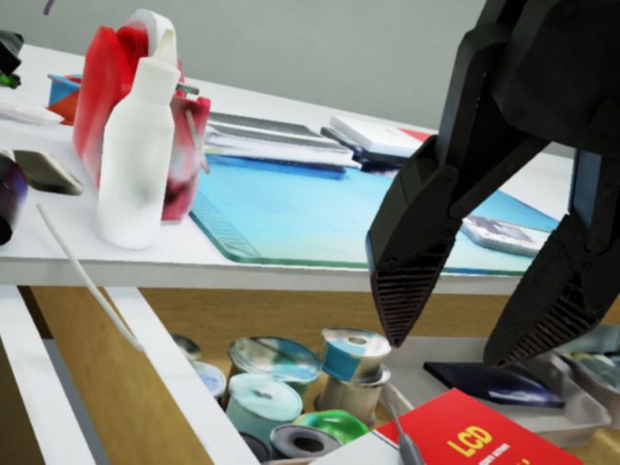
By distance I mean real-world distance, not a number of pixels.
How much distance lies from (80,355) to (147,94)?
0.167 meters

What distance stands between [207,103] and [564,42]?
0.892ft

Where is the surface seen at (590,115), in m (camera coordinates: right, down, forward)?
(0.091, -0.038, 0.245)

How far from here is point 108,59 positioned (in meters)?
0.510

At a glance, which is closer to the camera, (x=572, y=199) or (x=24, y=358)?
(x=572, y=199)

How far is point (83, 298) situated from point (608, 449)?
39.4 cm

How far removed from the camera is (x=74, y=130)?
55.5 cm

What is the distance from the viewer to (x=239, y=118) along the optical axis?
27.84 inches

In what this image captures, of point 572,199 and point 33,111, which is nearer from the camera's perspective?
point 572,199

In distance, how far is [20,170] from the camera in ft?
1.340

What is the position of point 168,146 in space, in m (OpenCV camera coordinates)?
(-0.079, -0.048, 0.415)

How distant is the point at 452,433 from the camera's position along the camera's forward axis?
1.327 feet

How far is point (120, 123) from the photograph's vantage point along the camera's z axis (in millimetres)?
404

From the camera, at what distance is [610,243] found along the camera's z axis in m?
0.295

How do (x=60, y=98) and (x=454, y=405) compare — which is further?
(x=60, y=98)

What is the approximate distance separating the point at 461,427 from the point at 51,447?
0.221 metres

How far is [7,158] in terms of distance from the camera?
40.4 cm
